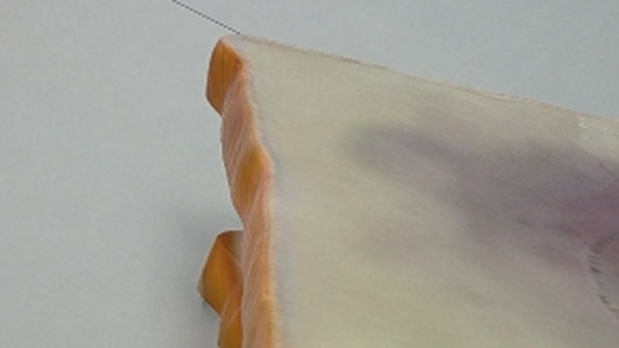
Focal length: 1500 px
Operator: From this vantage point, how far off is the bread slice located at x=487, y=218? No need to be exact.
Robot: About 20 cm
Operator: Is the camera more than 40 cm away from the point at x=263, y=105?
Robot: No
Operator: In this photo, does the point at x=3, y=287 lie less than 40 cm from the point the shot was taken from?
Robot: Yes
